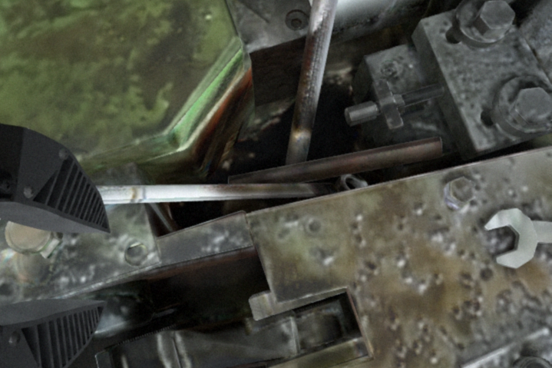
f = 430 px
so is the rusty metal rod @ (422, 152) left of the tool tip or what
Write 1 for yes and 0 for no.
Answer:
0
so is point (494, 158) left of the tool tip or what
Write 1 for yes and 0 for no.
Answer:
0
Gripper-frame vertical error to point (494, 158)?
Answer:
72 mm up
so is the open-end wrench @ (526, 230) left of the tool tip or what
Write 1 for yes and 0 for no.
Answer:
0
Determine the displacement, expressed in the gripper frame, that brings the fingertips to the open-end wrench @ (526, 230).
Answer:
230 mm to the right, 24 mm up and 111 mm forward
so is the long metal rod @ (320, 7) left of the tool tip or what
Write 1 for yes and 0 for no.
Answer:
0
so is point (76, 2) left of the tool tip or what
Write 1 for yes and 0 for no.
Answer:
1
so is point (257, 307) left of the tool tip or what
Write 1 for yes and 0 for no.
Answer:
0
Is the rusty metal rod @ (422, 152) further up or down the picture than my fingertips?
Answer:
up
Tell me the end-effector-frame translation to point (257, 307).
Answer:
62 mm to the right, 25 mm down and 119 mm forward
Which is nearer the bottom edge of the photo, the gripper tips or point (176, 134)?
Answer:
the gripper tips
